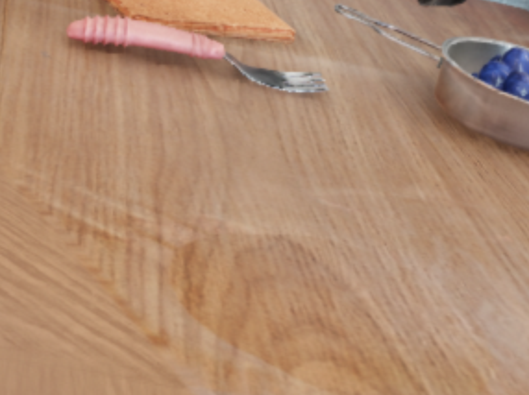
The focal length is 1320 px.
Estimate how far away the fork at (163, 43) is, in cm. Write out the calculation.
Physical size: about 13.5 cm
Edges: (72, 22), (322, 81)
Size in the image = sqrt((322 - 72)^2 + (81 - 22)^2) = 257 px
Distance from the camera = focal length * physical size / size in the image = 1320 * 13.5 / 257 = 69.3 cm
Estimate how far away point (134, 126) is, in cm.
58.5
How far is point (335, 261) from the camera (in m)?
0.515
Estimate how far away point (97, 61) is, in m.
0.646
